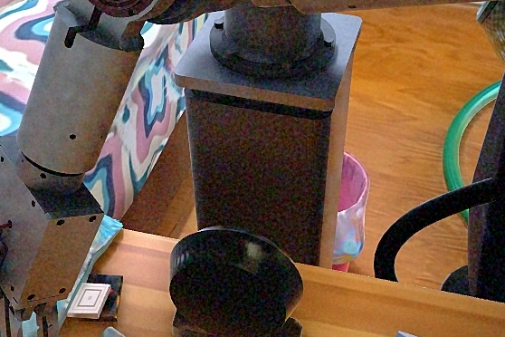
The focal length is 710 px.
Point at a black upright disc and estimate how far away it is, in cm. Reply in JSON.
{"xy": [242, 307], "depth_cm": 55.3}
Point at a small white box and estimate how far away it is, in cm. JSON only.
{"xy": [88, 305], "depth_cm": 63.3}
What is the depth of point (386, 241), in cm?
80.9
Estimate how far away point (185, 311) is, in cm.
57.9
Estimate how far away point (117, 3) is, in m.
0.377
